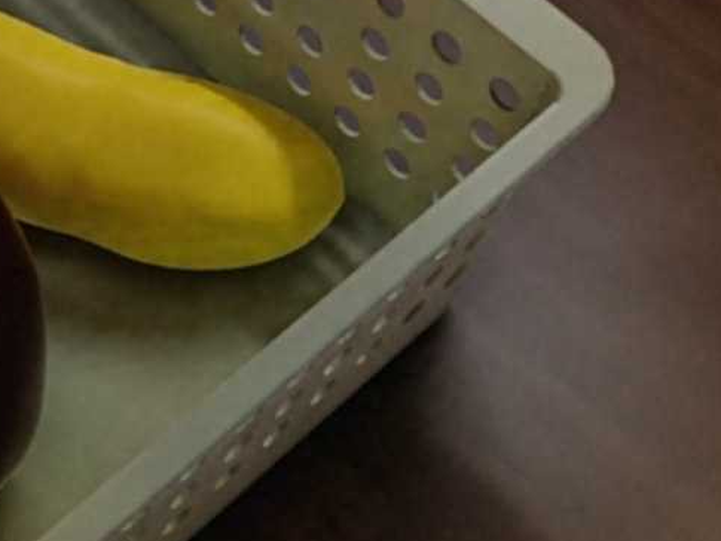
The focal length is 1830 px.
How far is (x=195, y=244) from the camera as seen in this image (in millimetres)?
413

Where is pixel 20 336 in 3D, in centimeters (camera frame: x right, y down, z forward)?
(-6.7, 1.3, 35.9)

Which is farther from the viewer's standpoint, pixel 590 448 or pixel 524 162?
pixel 590 448

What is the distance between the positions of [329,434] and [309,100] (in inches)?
3.23

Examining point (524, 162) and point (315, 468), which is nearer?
point (524, 162)

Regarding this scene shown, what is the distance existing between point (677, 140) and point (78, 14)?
0.524ft

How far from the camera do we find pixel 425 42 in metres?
0.40

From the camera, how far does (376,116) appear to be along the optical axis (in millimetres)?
428

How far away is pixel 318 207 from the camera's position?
0.42 meters

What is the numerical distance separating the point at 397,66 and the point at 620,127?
3.64 inches

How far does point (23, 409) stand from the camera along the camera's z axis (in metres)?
0.36

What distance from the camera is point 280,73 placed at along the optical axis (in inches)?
17.51

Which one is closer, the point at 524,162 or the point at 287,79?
the point at 524,162

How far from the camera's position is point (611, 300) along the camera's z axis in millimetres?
452

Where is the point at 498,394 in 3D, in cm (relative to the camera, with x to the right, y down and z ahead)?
(3.3, 2.9, 43.3)

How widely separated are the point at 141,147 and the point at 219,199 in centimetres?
2.1

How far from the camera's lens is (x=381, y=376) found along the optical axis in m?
0.43
